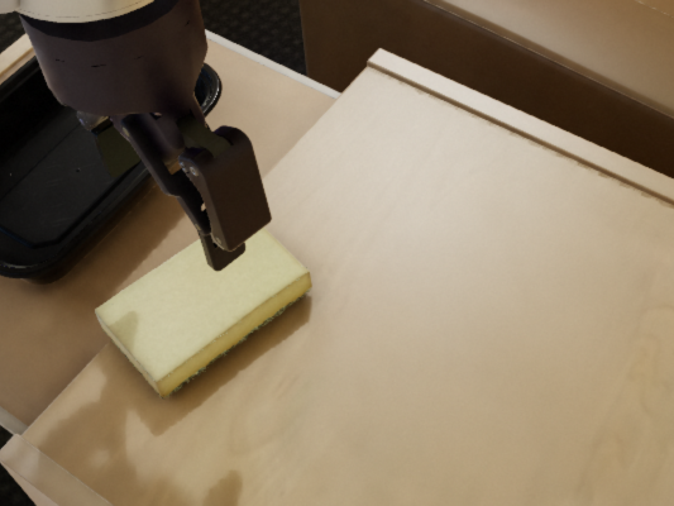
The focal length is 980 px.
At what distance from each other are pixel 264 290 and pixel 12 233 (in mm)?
220

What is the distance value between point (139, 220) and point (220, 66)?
6.34 inches

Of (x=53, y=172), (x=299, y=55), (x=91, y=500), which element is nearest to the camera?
(x=91, y=500)

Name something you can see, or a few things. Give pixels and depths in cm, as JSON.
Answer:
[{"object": "yellow sponge", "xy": [190, 294], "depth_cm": 58.8}]

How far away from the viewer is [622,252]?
0.617 metres

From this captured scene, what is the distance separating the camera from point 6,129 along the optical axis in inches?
28.81

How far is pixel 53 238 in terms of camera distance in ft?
2.263

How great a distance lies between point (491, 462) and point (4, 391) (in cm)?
31.1

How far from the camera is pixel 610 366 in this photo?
57.1cm

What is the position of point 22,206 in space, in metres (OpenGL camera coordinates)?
(-0.228, 0.033, -0.708)

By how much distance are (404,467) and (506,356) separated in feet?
0.306

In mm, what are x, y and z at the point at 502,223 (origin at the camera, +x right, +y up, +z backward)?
(108, 19, -635)

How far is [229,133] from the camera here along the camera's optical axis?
430 millimetres

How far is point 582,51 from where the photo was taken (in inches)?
30.28

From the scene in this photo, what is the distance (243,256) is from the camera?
60.2 centimetres

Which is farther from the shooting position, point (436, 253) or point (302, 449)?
point (436, 253)

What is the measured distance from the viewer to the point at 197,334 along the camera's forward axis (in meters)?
0.571

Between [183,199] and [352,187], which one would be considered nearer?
[183,199]
